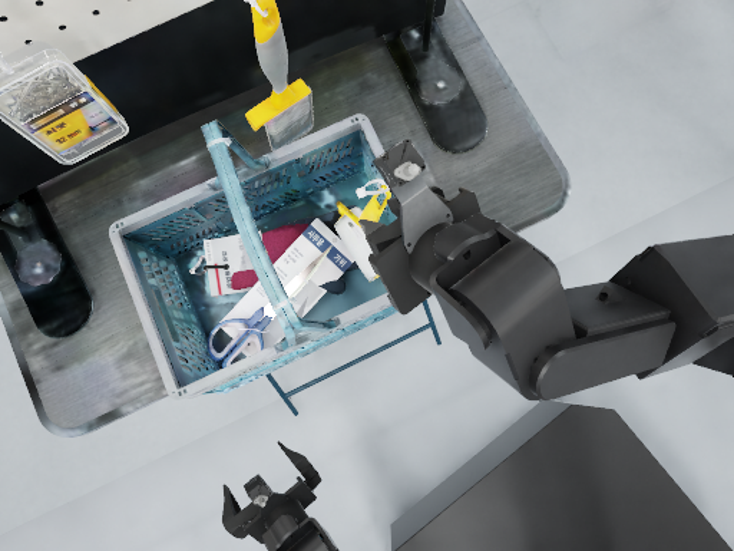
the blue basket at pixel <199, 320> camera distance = 0.686 meters
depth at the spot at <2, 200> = 0.703 meters
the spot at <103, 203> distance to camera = 0.723 meters
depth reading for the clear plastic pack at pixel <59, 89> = 0.386 meters
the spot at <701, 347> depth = 0.458 meters
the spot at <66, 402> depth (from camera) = 0.677 meters
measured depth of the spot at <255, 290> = 0.671 meters
